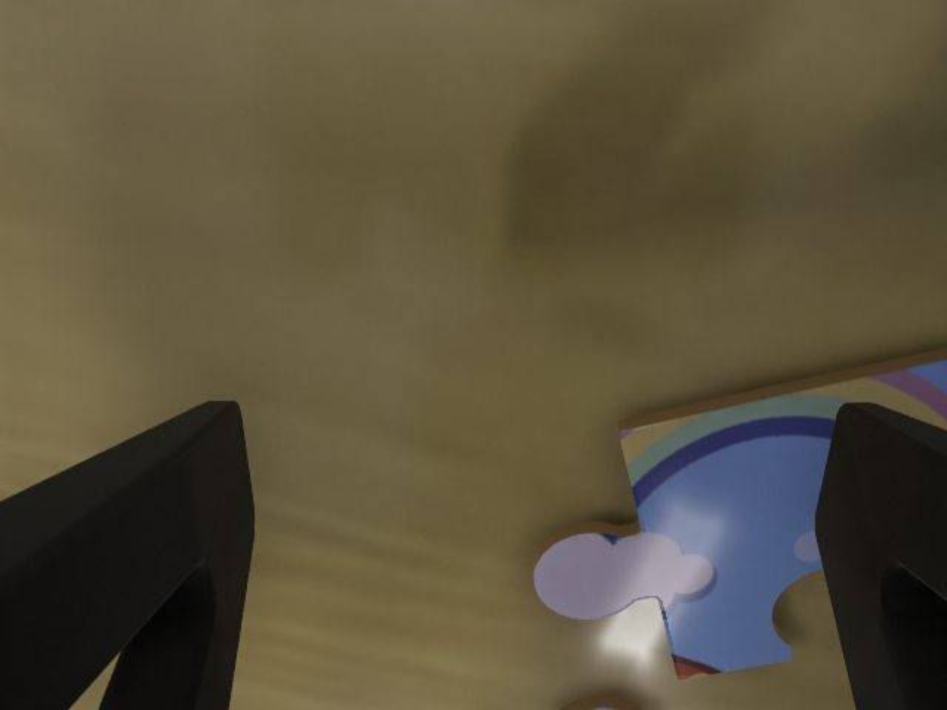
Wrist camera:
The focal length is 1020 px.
Projected onto the approach axis, the distance from the fingertips to the point at 934,366 comes to 0.024 metres.
The side offset from the fingertips to the point at 913,355 works out to 0.045 metres right.
Along the gripper's pointing direction, the point at 913,355 lies ahead of the fingertips by 0.027 metres.
To grasp the point at 722,404, the jaws have to slide right.
Compared with the jaws, the point at 934,366 is off to the right.
